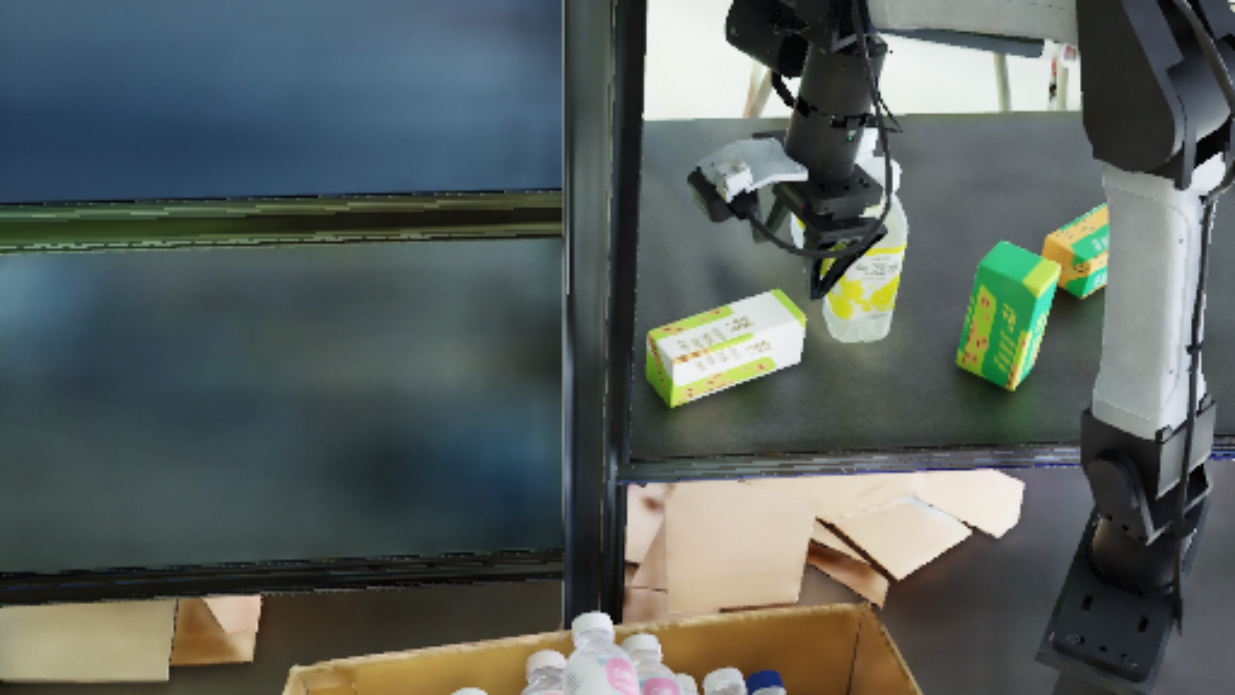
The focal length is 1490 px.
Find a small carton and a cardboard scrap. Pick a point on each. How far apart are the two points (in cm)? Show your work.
Small carton: at (676, 368), depth ≈ 119.9 cm
Cardboard scrap: at (712, 546), depth ≈ 171.3 cm
Difference across the image ≈ 22.1 cm
Depth difference = 171.3 - 119.9 = 51.4 cm
Straight-line distance = √(difference across the image² + depth difference²) = √(22.1² + 51.4²) = 55.9 cm
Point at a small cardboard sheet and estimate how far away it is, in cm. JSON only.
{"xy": [191, 643], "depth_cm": 160.6}
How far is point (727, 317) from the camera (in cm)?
123.7
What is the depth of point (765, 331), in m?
1.228
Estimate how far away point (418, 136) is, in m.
1.045
